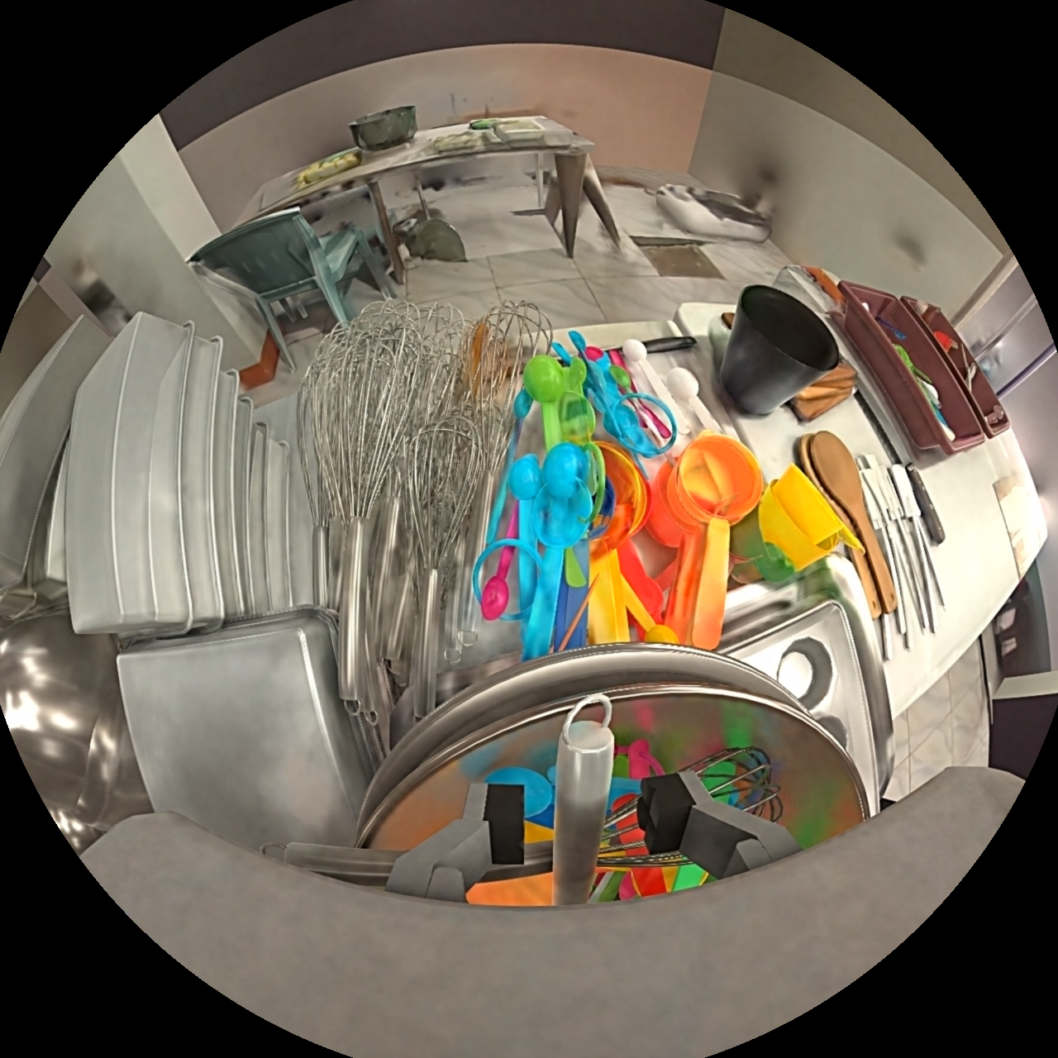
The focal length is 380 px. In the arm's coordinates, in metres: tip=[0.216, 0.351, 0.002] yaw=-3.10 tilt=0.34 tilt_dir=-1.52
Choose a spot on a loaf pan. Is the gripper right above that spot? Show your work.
Loaf pan: at (127, 383)
Going straight down, the gripper lands at: (579, 788)
Error right in the image ≈ -0.278 m
Error up in the image ≈ 0.178 m
Image right, in the arm's axes = (cos(yaw), sin(yaw)) = (cos(-3.10), sin(-3.10)) = (-0.999, -0.042)
Image up, in the arm's axes = (-sin(yaw), cos(yaw)) = (0.042, -0.999)
Move = error right * image right + error up * image up = -0.278 * (-0.999, -0.042) + 0.178 * (0.042, -0.999) = (0.285, -0.166) m
Goal = tip + move = (0.216, 0.351) + (0.285, -0.166) = (0.501, 0.185) m
Distance to move = sqrt(0.285^2 + (-0.166)^2) = 0.330 m
Lined up (within 0.02 m)? 0.330 >= 0.02, so no
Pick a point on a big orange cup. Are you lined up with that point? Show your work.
Big orange cup: at (710, 586)
Going straight down, the gripper lands at: (579, 788)
Error right in the image ≈ 0.108 m
Error up in the image ≈ 0.081 m
Image right, in the arm's axes = (cos(yaw), sin(yaw)) = (cos(-3.10), sin(-3.10)) = (-0.999, -0.042)
Image up, in the arm's axes = (-sin(yaw), cos(yaw)) = (0.042, -0.999)
Move = error right * image right + error up * image up = 0.108 * (-0.999, -0.042) + 0.081 * (0.042, -0.999) = (-0.104, -0.085) m
Goal = tip + move = (0.216, 0.351) + (-0.104, -0.085) = (0.112, 0.266) m
Distance to move = sqrt((-0.104)^2 + (-0.085)^2) = 0.134 m
Lined up (within 0.02 m)? 0.134 >= 0.02, so no
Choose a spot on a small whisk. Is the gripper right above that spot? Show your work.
Small whisk: at (431, 583)
Going straight down, the gripper lands at: (579, 788)
Error right in the image ≈ -0.079 m
Error up in the image ≈ 0.085 m
Image right, in the arm's axes = (cos(yaw), sin(yaw)) = (cos(-3.10), sin(-3.10)) = (-0.999, -0.042)
Image up, in the arm's axes = (-sin(yaw), cos(yaw)) = (0.042, -0.999)
Move = error right * image right + error up * image up = -0.079 * (-0.999, -0.042) + 0.085 * (0.042, -0.999) = (0.082, -0.082) m
Goal = tip + move = (0.216, 0.351) + (0.082, -0.082) = (0.298, 0.269) m
Distance to move = sqrt(0.082^2 + (-0.082)^2) = 0.116 m
Lined up (within 0.02 m)? 0.116 >= 0.02, so no
